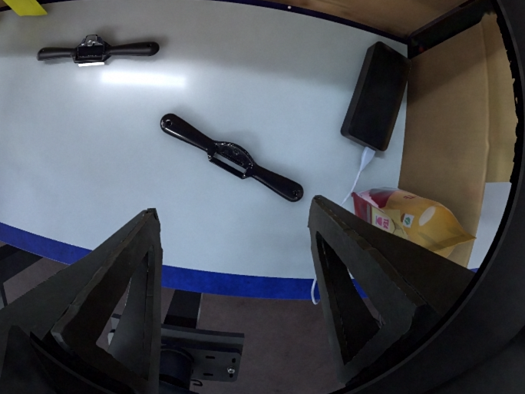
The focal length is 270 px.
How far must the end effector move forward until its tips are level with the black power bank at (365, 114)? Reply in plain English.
The approach-axis offset between the TCP and the black power bank at (365, 114) is 8.7 inches.
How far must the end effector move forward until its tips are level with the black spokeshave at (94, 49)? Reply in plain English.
The approach-axis offset between the TCP and the black spokeshave at (94, 49) is 11.7 inches.
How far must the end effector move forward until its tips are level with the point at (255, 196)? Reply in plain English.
The approach-axis offset between the TCP and the point at (255, 196) is 8.0 inches.
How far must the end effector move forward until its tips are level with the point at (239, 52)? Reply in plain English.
The approach-axis offset between the TCP and the point at (239, 52) is 11.7 inches.
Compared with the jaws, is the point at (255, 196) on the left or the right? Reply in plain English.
The point at (255, 196) lies to the gripper's right.
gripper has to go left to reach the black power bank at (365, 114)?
No.
